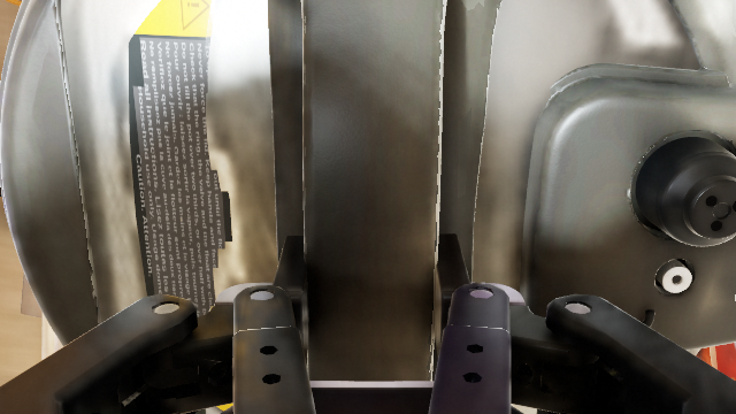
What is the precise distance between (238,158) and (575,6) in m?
0.109

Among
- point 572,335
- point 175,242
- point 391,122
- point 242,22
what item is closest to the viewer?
point 572,335

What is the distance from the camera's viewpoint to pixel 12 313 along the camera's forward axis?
1.424 m

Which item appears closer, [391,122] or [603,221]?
[391,122]

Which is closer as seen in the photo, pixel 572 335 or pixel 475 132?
pixel 572 335

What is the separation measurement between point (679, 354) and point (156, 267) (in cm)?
16.4

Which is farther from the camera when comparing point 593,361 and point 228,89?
point 228,89

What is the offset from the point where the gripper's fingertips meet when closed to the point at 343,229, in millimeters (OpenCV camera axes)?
(-7, -11, -27)

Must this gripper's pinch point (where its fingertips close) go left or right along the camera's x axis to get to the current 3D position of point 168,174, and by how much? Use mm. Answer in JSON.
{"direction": "left", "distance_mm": 63}

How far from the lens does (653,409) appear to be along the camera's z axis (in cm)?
12.1

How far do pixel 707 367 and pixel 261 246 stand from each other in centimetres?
14.1

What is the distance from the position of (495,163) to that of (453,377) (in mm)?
116

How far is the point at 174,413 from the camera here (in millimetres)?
145

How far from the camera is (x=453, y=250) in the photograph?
180 mm

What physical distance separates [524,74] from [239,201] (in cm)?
9.5

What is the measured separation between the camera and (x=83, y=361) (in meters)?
0.123

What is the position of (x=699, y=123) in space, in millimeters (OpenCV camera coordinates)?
(95, -24, 202)

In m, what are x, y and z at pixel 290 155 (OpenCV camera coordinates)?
(-0.023, -0.015, 0.210)

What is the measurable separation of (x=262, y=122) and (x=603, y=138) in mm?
100

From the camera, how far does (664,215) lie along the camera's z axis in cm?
19.6

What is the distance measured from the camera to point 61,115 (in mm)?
219

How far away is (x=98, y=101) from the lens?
217 millimetres

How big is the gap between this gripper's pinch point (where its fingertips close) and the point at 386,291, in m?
0.023

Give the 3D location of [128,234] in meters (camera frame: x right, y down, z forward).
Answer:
(-0.078, 0.009, 0.230)

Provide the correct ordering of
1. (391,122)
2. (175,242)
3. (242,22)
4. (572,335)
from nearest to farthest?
(572,335) < (391,122) < (242,22) < (175,242)

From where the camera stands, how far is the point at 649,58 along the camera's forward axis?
210 mm

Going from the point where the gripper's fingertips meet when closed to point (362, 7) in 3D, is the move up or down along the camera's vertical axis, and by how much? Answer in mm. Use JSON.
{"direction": "up", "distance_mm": 62}
